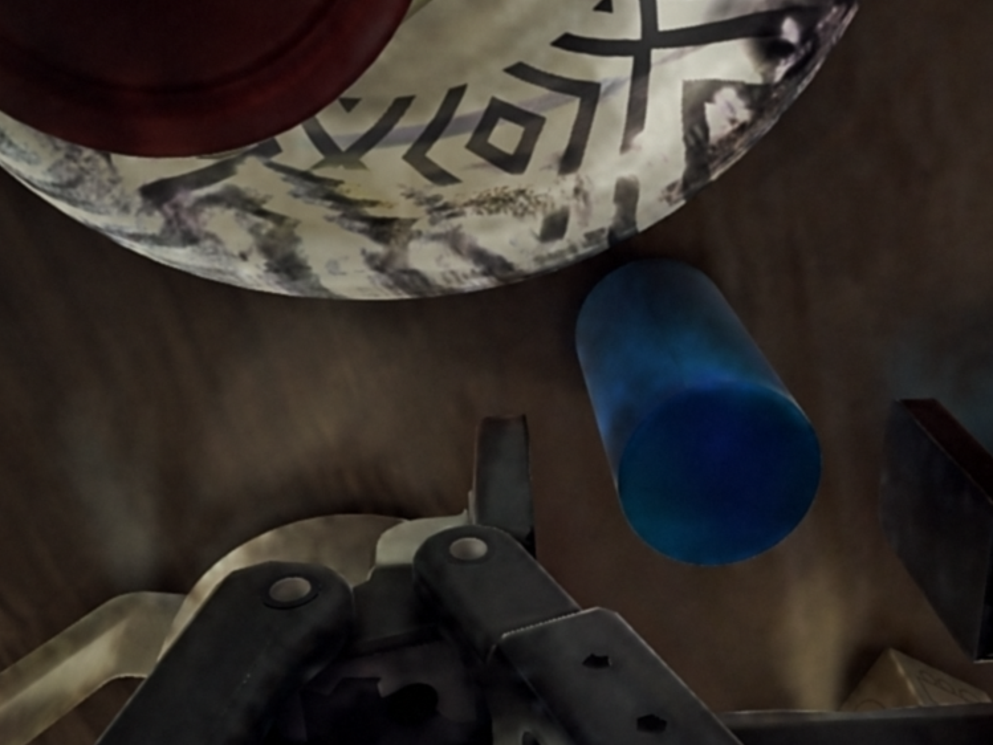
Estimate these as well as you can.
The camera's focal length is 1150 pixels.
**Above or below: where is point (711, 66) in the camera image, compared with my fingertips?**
Point (711, 66) appears above the fingertips in the camera image.

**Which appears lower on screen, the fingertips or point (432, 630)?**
In the photo, point (432, 630) appears lower than the fingertips.

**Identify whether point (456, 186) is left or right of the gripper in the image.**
That's left.

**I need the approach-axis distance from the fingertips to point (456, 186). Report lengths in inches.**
Point (456, 186) is 0.7in ahead.

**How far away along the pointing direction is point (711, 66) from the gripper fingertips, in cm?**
About 1.0cm, forward only.

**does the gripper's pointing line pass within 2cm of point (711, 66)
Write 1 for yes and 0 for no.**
0

